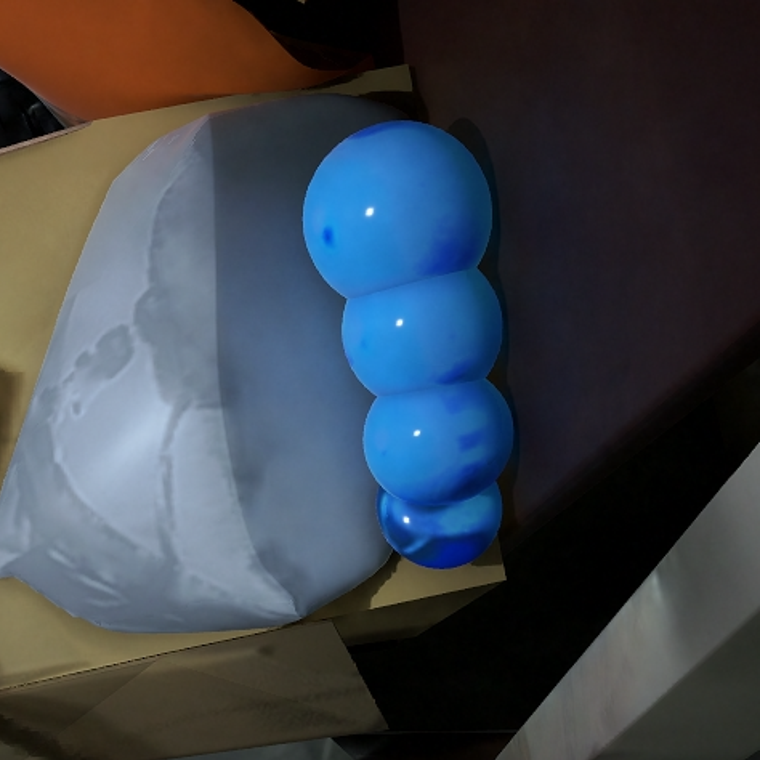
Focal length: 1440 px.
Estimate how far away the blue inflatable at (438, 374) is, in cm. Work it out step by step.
True span ≈ 36.3 cm
Opposite edges: (374, 125), (484, 551)
Span in the image = √((484 − 374)² + (551 − 125)²) = 440 px
Depth = focal length × true span / span in the image = 1440 × 36.3 / 440 = 118.8 cm
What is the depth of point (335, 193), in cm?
113.7
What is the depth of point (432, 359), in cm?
114.4
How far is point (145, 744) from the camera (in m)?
1.289
